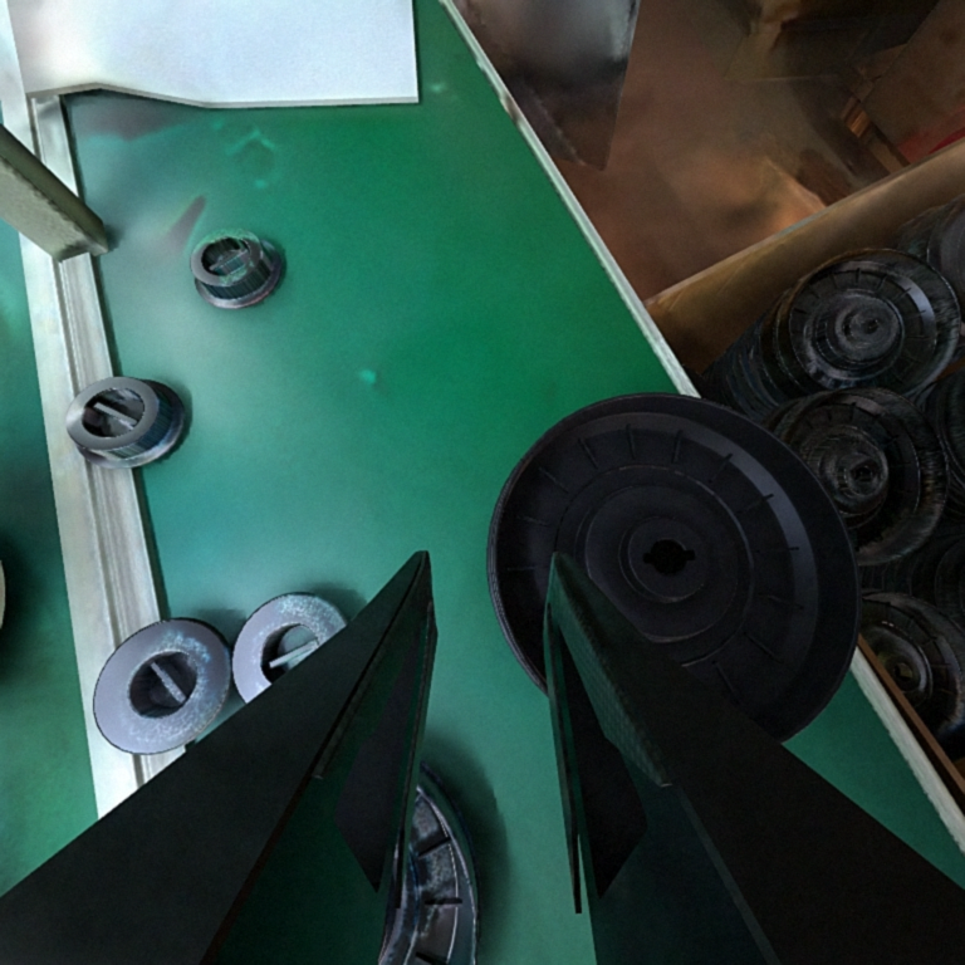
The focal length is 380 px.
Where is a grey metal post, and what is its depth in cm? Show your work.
Position in the image: (28, 211)
Endpoints: (15, 229), (61, 181)
Span in pixels = sqrt((61 - 15)^2 + (229 - 181)^2) = 66 px
True span: about 4.3 cm
Distance = focal length * true span / span in pixels = 380 * 4.3 / 66 = 24.8 cm
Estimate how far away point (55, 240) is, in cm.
25.1
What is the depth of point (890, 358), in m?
0.333
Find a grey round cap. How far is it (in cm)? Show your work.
Position in the image: (137, 708)
Endpoints: (120, 643), (205, 728)
Span in pixels = sqrt((205 - 120)^2 + (728 - 643)^2) = 120 px
True span: about 5.9 cm
Distance = focal length * true span / span in pixels = 380 * 5.9 / 120 = 18.7 cm
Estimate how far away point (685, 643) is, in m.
0.153
